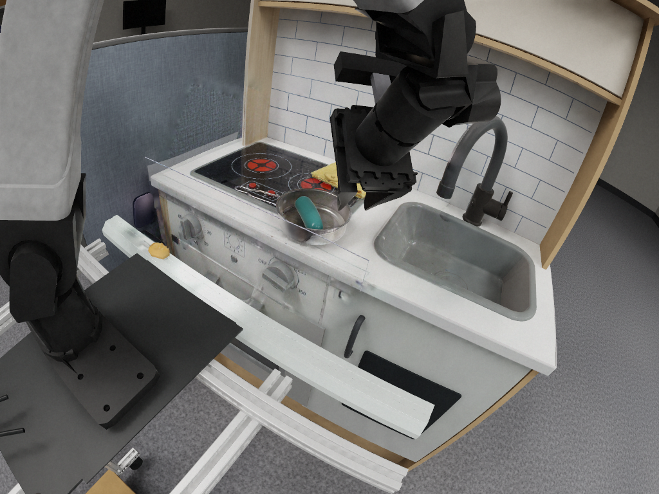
Guess how far the oven knob near (281, 276) is from the lens. Report lengths in centimeters. Digits only.
43.2
What's the camera's distance to the teal green cylinder near (310, 211) in centimeters? Digits only.
41.2
What's the range from the camera to the point at (298, 158) in centimeters? Digits only.
59.9
Estimate how far from the lens the point at (495, 213) is. Report lengths in centimeters. Digits only.
48.2
Which is closest to the camera between the point at (20, 275) and the point at (416, 216)?
point at (20, 275)
Which is further into the scene, the point at (466, 146) or the point at (428, 177)?
point at (428, 177)
